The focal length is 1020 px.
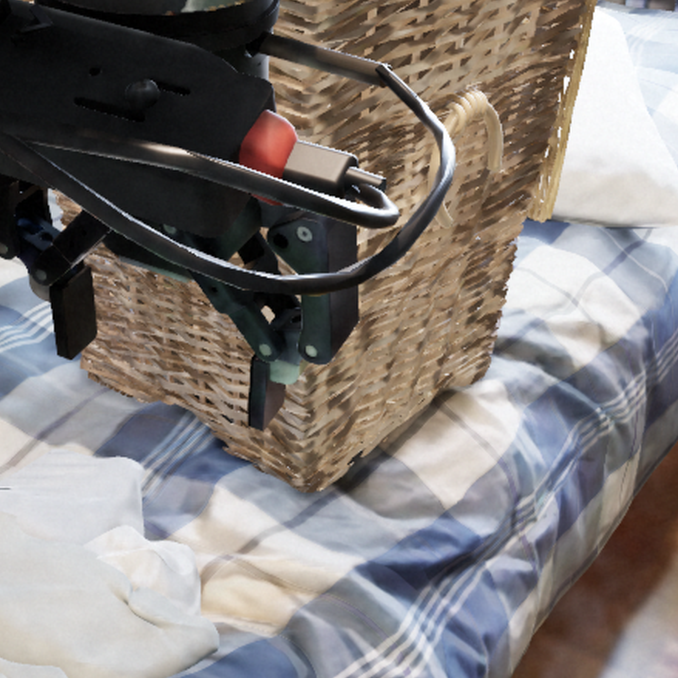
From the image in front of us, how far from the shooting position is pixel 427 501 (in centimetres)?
92.0

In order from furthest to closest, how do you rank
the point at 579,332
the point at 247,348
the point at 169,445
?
the point at 579,332 > the point at 169,445 > the point at 247,348

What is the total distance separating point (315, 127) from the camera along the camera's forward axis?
667mm

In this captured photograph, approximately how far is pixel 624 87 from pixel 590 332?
431mm

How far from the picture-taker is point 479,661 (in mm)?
861

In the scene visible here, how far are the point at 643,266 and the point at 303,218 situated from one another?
3.474ft

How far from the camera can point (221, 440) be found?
0.93 metres

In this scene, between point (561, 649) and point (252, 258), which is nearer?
point (252, 258)

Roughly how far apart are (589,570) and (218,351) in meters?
1.08

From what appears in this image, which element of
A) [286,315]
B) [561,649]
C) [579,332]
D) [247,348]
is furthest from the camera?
[561,649]

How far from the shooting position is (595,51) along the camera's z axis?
1.47m

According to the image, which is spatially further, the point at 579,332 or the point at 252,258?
the point at 579,332

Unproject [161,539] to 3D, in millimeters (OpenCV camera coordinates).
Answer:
(-147, 166, 827)

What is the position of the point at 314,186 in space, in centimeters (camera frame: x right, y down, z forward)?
(-0.6, -3.6, 24.0)

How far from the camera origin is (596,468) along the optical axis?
3.808 feet

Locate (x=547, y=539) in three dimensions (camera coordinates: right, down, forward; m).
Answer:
(0.209, 0.202, 1.022)

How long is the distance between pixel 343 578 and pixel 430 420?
9.16 inches

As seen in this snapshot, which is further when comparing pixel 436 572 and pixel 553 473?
pixel 553 473

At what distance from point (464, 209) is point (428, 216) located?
635 millimetres

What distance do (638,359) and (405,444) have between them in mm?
424

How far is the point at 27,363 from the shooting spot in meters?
1.04

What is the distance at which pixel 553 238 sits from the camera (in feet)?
4.28

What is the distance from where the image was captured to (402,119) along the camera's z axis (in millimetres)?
728
